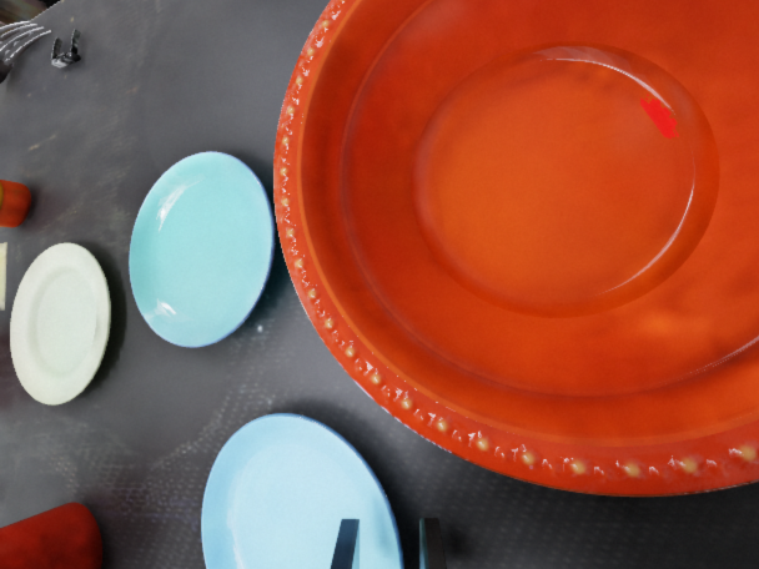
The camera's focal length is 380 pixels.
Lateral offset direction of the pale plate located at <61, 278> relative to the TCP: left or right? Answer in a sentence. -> The pale plate located at <61, 278> is positioned to the gripper's left.
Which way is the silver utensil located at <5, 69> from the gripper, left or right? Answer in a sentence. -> From the hand's current position, the silver utensil located at <5, 69> is to the left.
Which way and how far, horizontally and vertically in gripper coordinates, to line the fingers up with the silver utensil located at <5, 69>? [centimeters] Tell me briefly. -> It's 30.7 cm to the left and 26.2 cm up.
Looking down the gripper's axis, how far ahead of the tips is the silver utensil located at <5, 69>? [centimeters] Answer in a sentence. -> The fingertips would come level with the silver utensil located at <5, 69> after a forward move of 12.8 cm.
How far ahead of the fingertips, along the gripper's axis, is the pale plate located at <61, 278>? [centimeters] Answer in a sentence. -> Counting only the direction the gripper points, the pale plate located at <61, 278> is ahead of the jaw tips by 9.5 cm.
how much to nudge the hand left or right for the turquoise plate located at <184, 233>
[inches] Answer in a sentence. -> Measured left/right from the fingertips, the turquoise plate located at <184, 233> sits 4.5 in to the left.
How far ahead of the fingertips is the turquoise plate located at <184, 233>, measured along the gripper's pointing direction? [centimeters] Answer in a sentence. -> Counting only the direction the gripper points, the turquoise plate located at <184, 233> is ahead of the jaw tips by 5.5 cm.
